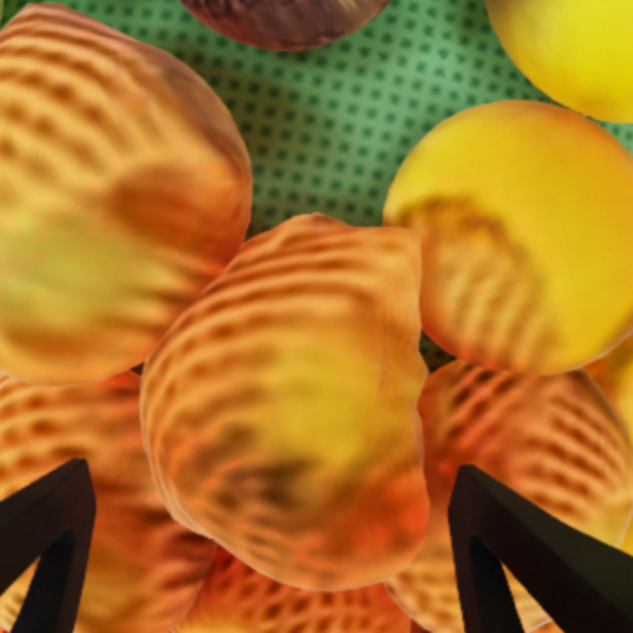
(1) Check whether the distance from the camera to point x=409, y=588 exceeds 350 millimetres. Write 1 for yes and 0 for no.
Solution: 0
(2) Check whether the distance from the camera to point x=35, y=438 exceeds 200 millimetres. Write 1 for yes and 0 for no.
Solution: 0
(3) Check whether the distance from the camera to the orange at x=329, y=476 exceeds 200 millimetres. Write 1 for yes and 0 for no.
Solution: 0
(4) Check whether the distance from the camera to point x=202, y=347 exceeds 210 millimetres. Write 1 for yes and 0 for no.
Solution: 0
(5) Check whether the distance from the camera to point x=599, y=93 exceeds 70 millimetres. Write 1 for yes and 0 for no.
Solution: 1
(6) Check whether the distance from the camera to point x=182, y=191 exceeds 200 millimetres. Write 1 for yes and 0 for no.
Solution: 0
